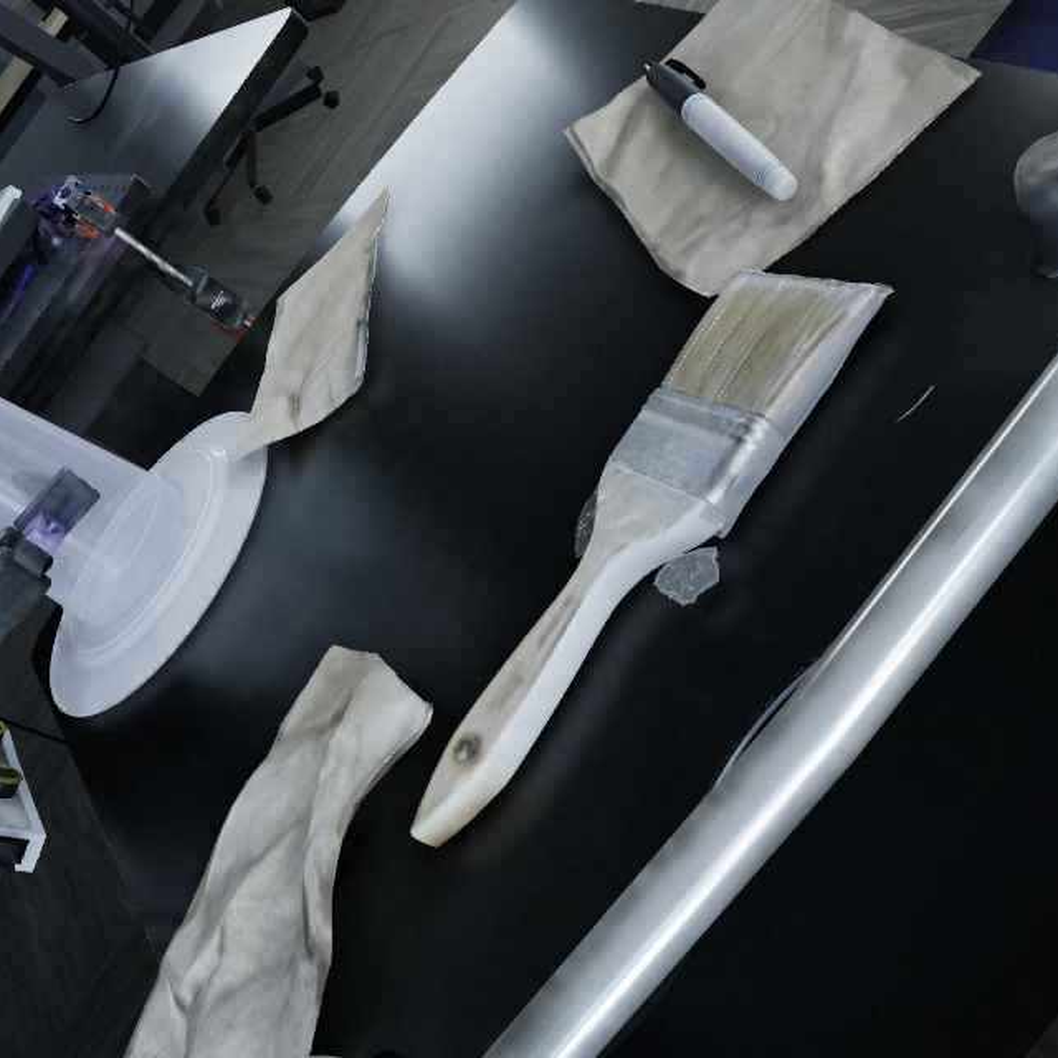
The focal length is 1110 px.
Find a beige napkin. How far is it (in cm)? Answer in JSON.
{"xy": [257, 999], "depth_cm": 35.4}
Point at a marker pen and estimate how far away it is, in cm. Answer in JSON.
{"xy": [761, 171], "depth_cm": 37.3}
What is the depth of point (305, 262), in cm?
69.7
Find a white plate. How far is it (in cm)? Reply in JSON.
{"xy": [93, 670], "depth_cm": 58.0}
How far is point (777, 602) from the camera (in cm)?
29.3
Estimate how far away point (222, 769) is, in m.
0.451
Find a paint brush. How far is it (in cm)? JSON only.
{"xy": [766, 341], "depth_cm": 33.0}
